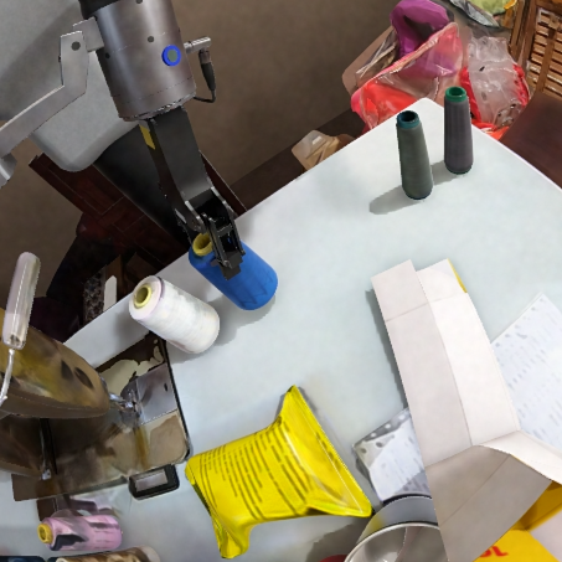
Could you check if the sewing machine located at (x=47, y=382) is closer to the camera than 20 in?
yes
delta depth the white thread cone located at (x=197, y=333) vs the yellow packet located at (x=248, y=478)? Use a full sentence.
Relative to the camera, the white thread cone located at (x=197, y=333) is deeper than the yellow packet located at (x=248, y=478) by 4.1 in.
How far off is the white machine lamp located at (x=16, y=324) from whoever took this picture? Use a full sentence.
The photo places the white machine lamp located at (x=16, y=324) at a depth of 7.8 in.
